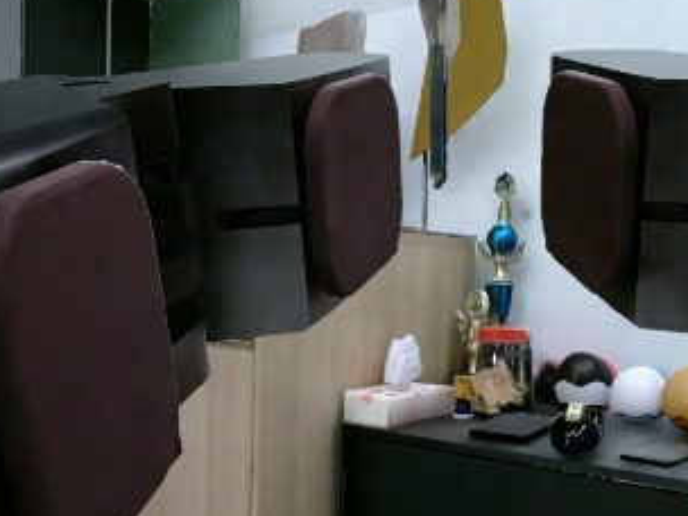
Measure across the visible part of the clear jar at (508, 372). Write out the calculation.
Real size ≈ 10.1 cm
Edge pixels: (475, 372), (531, 372)
Size in pixels = 531 - 475 = 56 px
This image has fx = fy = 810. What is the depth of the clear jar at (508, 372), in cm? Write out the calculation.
Distance = focal length * real size / size in pixels = 810 * 10.1 / 56 = 146.1 cm
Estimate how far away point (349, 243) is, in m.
0.115
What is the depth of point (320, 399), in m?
1.337
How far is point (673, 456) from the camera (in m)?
1.146
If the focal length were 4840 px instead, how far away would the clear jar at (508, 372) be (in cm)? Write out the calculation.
Distance = focal length * real size / size in pixels = 4840 * 10.1 / 56 = 872.9 cm
